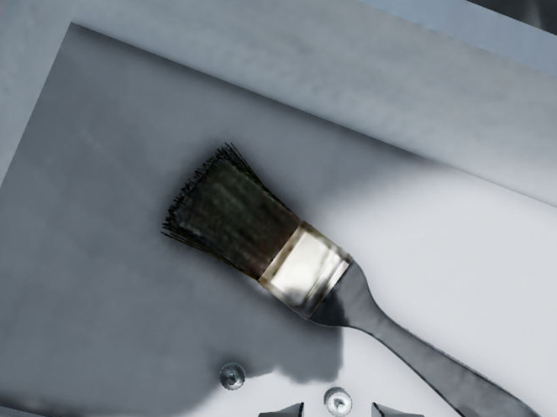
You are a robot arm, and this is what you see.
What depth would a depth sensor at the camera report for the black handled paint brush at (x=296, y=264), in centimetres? 27.4 cm
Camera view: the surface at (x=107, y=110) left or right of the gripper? Left
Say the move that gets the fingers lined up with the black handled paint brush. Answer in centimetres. 1.6 cm left, 4.9 cm up
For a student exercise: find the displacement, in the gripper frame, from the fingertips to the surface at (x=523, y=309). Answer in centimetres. 8.4 cm right, 2.8 cm up, 5.8 cm forward
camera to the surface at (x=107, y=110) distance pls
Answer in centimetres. 28.6 cm
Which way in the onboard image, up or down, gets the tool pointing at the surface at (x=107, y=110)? Up
